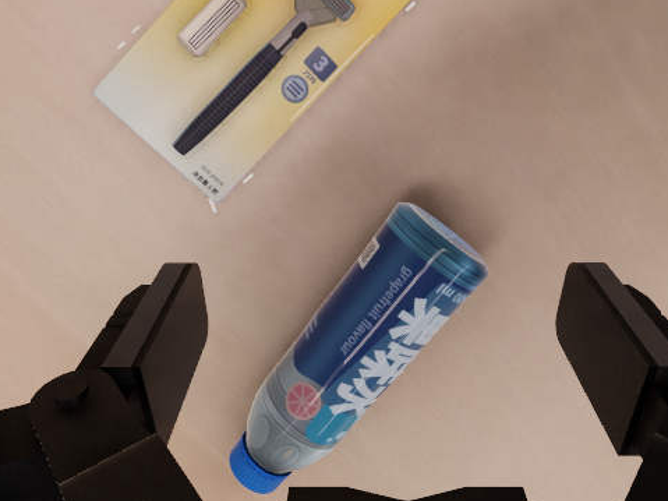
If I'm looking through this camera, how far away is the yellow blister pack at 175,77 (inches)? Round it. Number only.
12
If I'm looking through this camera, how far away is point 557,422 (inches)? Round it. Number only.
16
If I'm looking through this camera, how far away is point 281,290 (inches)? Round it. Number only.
14
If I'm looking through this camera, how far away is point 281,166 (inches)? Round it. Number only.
13
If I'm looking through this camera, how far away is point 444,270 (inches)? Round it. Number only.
11
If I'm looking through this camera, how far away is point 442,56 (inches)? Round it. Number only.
12
